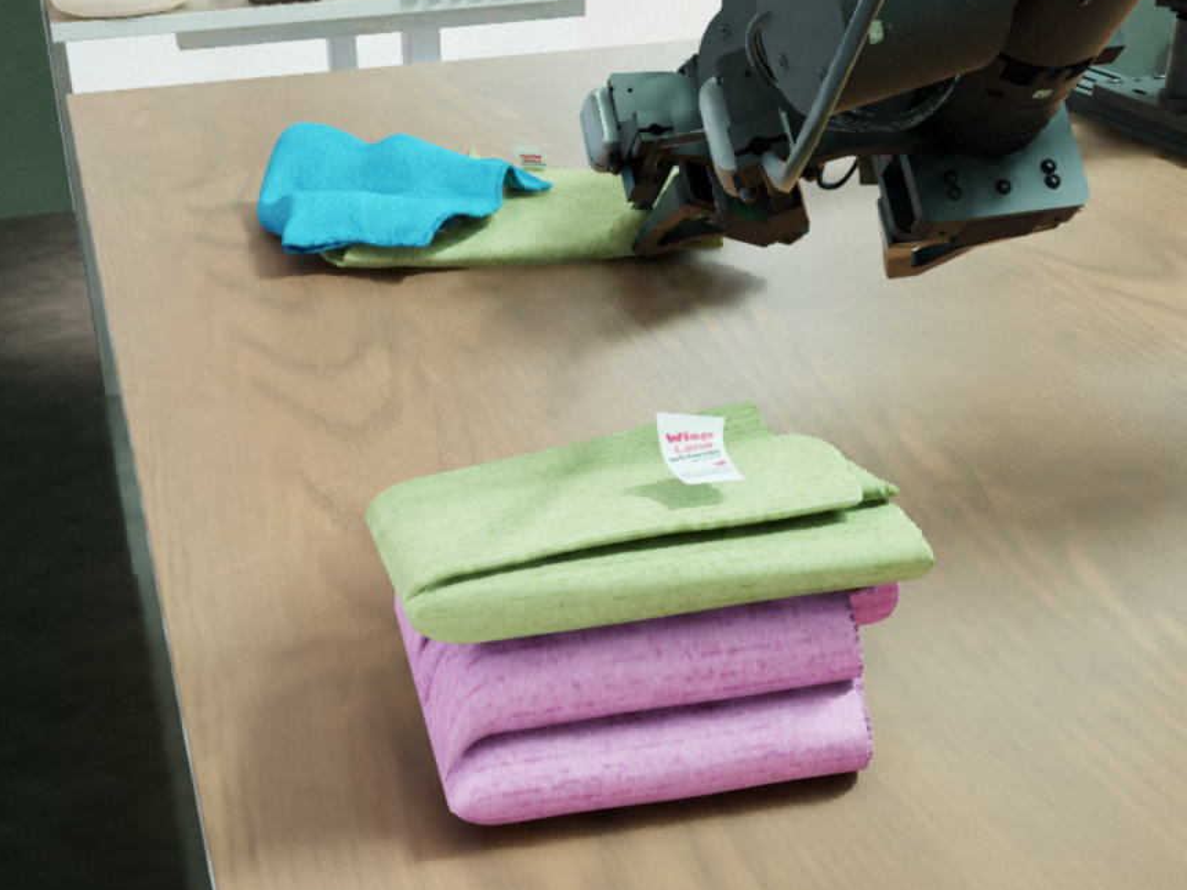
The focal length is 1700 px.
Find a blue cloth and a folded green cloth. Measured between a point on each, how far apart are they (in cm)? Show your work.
Blue cloth: at (333, 186), depth ≈ 109.9 cm
Folded green cloth: at (523, 545), depth ≈ 48.1 cm
Difference across the image ≈ 30.2 cm
Depth difference = 109.9 - 48.1 = 61.8 cm
Distance = sqrt(difference across the image^2 + depth difference^2) = sqrt(30.2^2 + 61.8^2) = 68.8 cm
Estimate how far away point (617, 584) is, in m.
0.48
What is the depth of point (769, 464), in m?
0.52
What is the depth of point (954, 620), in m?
0.61
